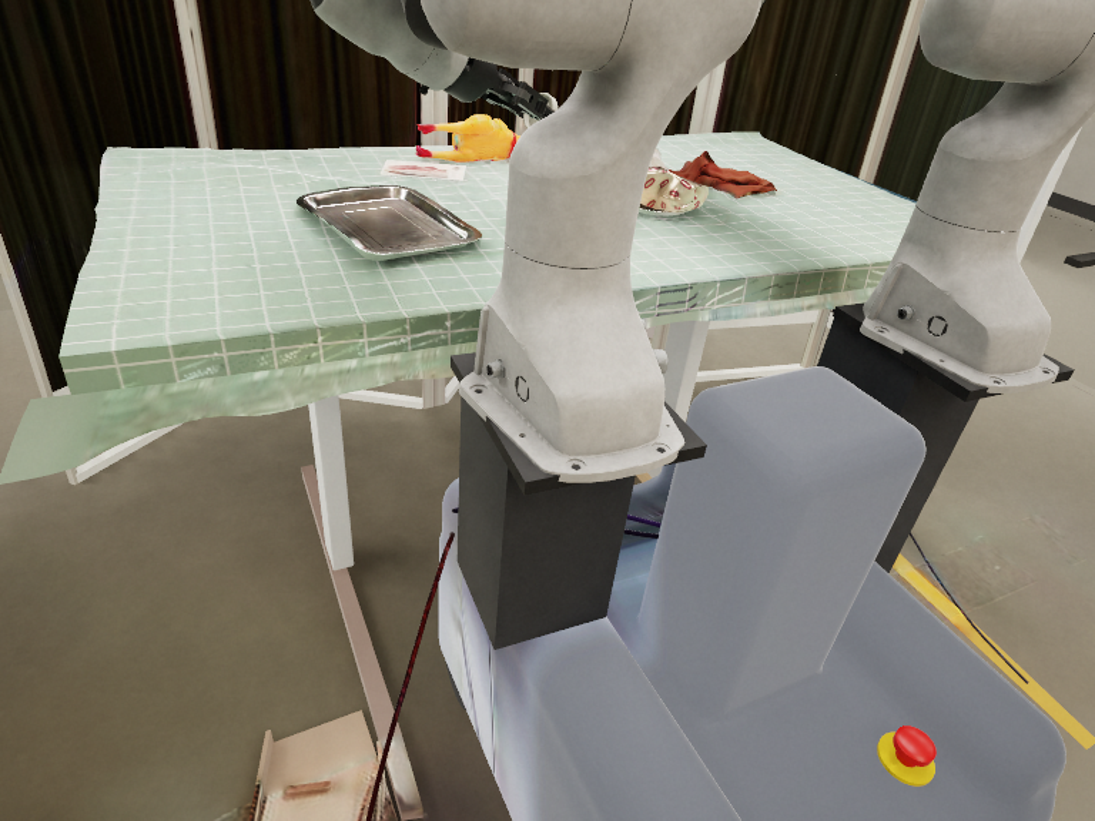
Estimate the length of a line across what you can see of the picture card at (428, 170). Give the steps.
Physical size ≈ 14.1 cm
Opposite edges: (383, 167), (464, 173)
Size in the image = √((464 − 383)² + (173 − 167)²) = 81 px
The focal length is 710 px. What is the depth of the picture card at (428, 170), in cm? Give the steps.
Depth = focal length × physical size / size in the image = 710 × 14.1 / 81 = 123.6 cm
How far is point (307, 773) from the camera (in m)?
1.066
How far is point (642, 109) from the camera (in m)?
0.513
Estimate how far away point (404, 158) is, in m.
1.289
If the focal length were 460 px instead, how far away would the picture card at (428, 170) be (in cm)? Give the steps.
Depth = focal length × physical size / size in the image = 460 × 14.1 / 81 = 80.1 cm
